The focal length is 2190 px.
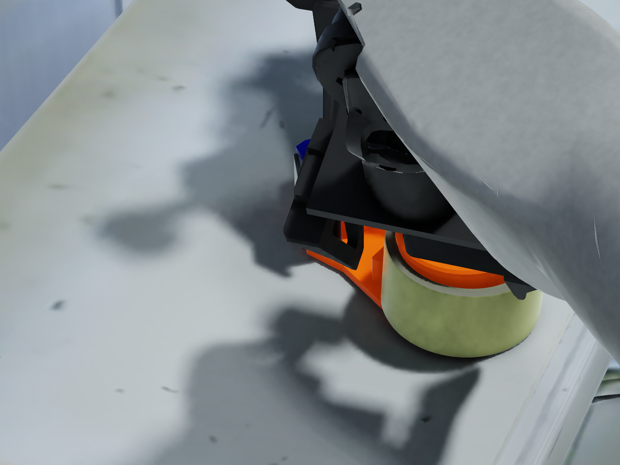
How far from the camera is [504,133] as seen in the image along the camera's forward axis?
850mm

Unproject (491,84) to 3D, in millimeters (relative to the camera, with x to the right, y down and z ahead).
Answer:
(72, -59, 867)

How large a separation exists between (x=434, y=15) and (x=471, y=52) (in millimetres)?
32

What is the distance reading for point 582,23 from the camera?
0.862m

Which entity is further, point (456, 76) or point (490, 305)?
point (490, 305)

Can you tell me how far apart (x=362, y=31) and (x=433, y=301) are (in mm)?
277

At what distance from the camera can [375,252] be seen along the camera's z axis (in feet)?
4.105

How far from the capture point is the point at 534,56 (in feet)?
2.835

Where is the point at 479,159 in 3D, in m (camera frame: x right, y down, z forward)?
(0.066, -0.028, 0.850)

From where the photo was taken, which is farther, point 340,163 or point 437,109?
point 340,163

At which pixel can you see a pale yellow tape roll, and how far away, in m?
[426,311], 1.173 m

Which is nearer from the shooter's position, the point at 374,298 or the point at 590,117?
the point at 590,117

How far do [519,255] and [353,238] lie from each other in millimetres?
304

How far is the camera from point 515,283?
107.9 cm

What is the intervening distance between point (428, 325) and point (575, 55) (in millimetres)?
347

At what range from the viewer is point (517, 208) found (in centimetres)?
83.8

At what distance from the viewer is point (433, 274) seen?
1.165 m

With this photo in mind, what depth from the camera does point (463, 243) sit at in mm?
1060
